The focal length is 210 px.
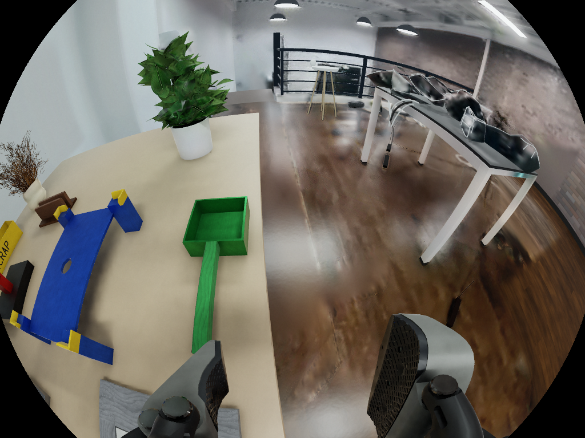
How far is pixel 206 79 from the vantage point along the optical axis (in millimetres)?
322

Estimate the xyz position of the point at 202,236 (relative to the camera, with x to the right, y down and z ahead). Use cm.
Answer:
(-13.3, 2.7, 29.4)

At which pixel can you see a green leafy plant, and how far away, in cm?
(188, 103), 36.9 cm

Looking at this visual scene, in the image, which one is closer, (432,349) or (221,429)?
(432,349)

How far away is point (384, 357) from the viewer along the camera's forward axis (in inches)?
2.56

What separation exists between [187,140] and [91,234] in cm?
28.7

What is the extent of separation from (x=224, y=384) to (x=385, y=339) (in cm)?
6.7

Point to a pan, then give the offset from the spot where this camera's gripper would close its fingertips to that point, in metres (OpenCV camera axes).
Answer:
(221,219), offset (-0.115, -0.059, 0.233)

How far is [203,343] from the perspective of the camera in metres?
0.168

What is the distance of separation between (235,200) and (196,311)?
0.175m

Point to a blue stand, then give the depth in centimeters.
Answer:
(66,299), 15.2 centimeters

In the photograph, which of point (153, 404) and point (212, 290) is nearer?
point (153, 404)

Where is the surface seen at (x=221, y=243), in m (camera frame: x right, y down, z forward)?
(-0.090, 0.031, 0.257)

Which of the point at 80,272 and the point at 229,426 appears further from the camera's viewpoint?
the point at 80,272

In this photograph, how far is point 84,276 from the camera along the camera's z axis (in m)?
0.181

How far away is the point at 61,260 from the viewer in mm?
189

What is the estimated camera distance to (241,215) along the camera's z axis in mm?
326

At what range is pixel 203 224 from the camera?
1.018ft

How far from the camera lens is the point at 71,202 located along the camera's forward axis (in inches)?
13.31

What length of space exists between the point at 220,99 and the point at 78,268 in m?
0.408
